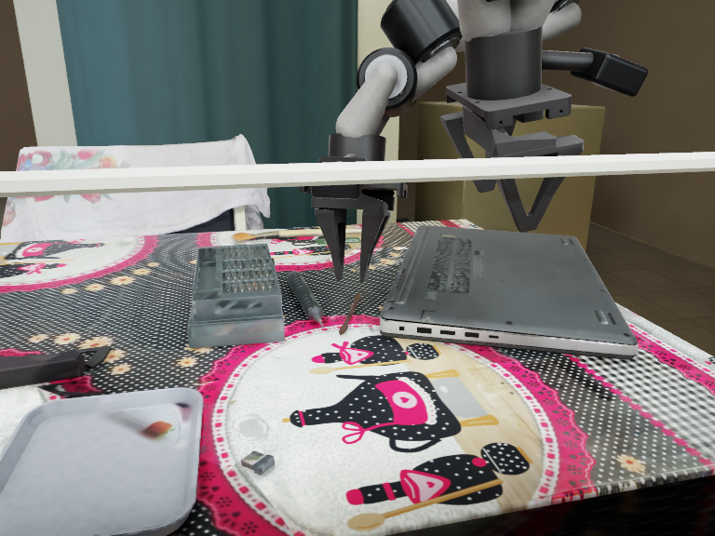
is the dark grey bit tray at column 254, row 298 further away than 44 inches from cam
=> Nope.
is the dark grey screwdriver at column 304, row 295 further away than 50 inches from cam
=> Nope.
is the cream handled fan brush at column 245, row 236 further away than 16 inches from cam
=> Yep.
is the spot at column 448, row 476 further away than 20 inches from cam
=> Nope.
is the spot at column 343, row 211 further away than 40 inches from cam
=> Nope.
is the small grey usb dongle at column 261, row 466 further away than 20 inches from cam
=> Nope.
